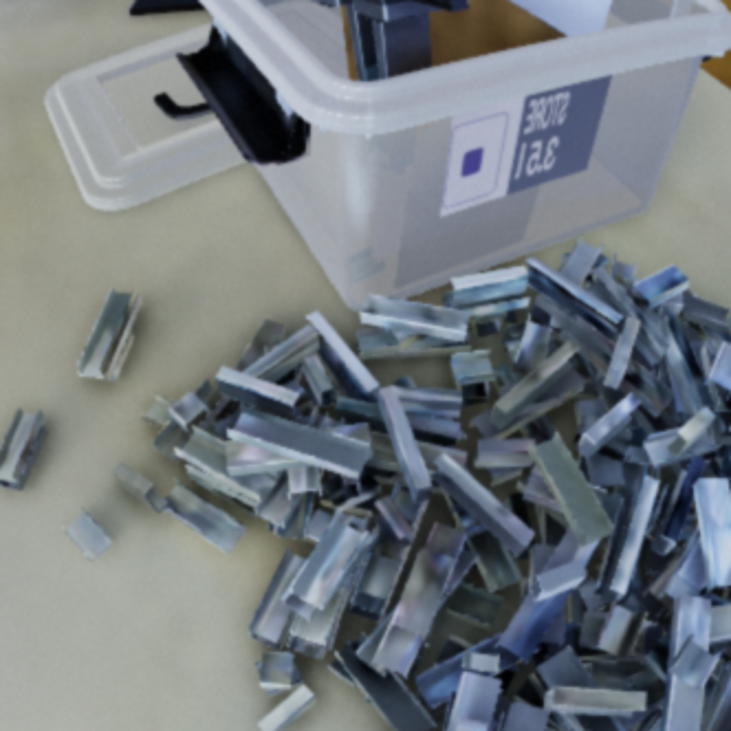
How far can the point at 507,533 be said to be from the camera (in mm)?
254

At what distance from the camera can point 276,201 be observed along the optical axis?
1.294 ft

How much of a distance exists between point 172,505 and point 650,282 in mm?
238

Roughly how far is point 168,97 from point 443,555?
360mm

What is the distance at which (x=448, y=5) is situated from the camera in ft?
0.678

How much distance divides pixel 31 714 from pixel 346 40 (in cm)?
37.4

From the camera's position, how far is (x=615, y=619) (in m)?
0.227

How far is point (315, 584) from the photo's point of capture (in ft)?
0.755

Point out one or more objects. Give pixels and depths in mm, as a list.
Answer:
- metal strip [439, 320]: 308 mm
- clear plastic box [415, 161]: 276 mm

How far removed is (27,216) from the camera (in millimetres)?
394

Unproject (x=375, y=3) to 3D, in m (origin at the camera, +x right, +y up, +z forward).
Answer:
(0.005, 0.133, 0.237)

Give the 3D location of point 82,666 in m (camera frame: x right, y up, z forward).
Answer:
(-0.108, -0.116, 0.239)

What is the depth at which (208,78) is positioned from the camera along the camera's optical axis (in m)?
0.309

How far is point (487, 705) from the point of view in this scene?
7.87 inches
